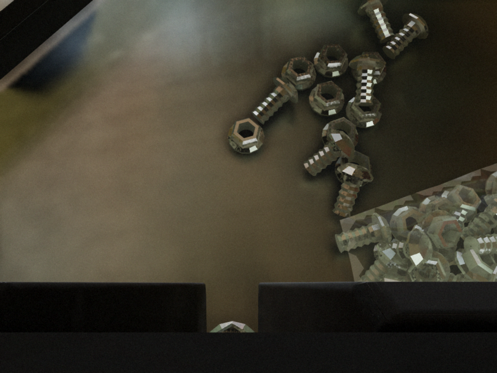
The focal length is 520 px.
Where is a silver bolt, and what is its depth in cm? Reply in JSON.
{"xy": [345, 193], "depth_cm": 14.8}
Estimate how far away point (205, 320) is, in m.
0.10
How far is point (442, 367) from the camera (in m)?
0.02
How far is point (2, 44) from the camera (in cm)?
15.9
